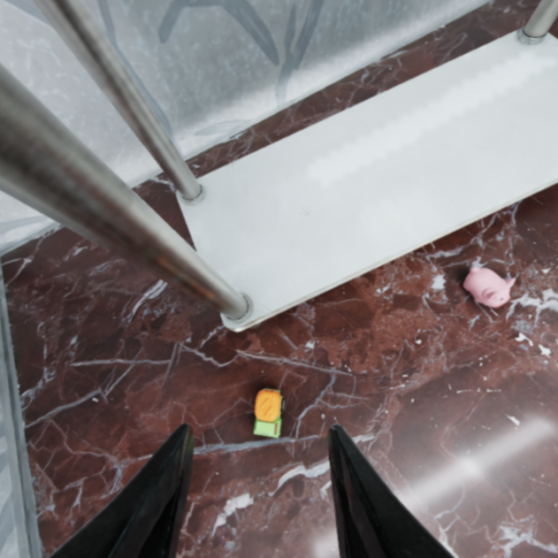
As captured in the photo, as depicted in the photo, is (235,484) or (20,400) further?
(20,400)

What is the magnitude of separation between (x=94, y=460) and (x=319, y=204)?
1.302 feet

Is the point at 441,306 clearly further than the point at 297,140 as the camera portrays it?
No

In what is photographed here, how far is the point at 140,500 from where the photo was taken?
5.5 cm

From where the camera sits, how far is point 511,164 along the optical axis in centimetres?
26.5

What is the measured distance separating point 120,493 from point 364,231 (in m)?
0.26

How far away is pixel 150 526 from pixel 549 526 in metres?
0.36

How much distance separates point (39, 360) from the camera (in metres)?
0.34

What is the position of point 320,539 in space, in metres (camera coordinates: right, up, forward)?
(0.042, -0.258, 0.226)

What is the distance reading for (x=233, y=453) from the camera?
10.35 inches

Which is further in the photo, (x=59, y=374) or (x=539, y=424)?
(x=59, y=374)

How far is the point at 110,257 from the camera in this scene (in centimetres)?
37.7

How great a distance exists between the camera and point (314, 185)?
11.45 inches

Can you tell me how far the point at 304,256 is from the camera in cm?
26.1

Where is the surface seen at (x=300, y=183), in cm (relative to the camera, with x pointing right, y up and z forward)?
(2.6, 10.9, 29.4)

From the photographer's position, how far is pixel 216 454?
0.27m

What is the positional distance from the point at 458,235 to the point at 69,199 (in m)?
0.38
